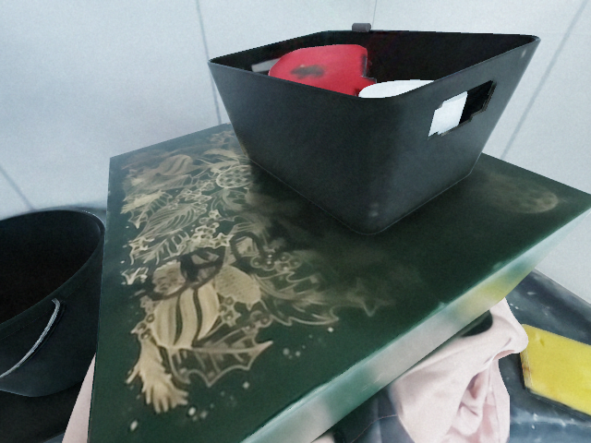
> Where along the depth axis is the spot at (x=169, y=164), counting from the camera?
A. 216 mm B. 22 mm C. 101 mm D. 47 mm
A
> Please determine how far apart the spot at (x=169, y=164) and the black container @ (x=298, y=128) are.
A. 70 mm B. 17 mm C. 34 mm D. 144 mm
D
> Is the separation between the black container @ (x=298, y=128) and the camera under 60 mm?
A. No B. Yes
A
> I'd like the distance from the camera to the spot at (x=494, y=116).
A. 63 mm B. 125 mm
B
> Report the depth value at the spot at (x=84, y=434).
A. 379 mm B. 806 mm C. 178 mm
C
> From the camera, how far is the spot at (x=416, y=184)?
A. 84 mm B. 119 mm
B
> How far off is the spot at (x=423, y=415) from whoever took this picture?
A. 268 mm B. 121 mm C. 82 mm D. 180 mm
D
